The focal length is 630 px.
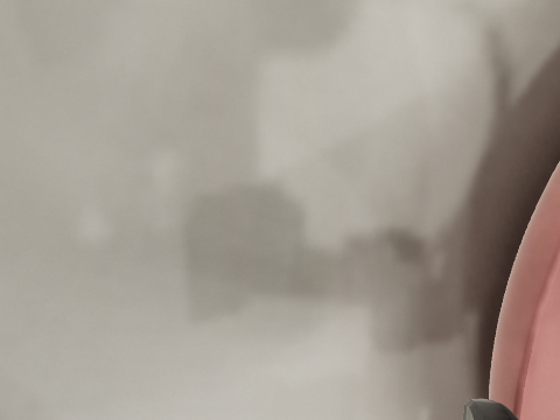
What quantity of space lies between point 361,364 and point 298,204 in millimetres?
42

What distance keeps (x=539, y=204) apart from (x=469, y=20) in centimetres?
4.2

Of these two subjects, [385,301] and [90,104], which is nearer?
[90,104]

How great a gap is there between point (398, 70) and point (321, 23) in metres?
0.02

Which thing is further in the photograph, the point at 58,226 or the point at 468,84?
the point at 468,84

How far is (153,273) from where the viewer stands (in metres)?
0.12

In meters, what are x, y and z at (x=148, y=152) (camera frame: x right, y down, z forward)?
(-0.024, -0.010, 0.116)

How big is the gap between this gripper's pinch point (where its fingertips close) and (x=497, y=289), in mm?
47

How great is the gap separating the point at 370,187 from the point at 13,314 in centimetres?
7.2

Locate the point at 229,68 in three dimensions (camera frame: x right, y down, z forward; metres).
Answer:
(-0.009, -0.026, 0.117)

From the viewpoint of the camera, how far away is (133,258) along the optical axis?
0.12 meters

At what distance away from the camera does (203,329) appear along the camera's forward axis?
0.13m

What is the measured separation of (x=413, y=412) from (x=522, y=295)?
0.04 m

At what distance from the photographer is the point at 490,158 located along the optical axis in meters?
0.14

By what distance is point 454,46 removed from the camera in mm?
132

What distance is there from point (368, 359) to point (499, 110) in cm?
6.4

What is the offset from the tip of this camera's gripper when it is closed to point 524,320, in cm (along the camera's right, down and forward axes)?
(0.0, -2.0, 1.1)

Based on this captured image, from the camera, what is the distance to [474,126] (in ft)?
0.46

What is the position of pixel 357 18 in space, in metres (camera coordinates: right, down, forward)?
(0.015, -0.038, 0.123)

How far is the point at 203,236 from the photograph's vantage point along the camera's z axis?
0.405 feet

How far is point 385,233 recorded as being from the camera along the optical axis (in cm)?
13.7

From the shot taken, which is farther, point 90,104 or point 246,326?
point 246,326

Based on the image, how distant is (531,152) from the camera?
0.15 meters
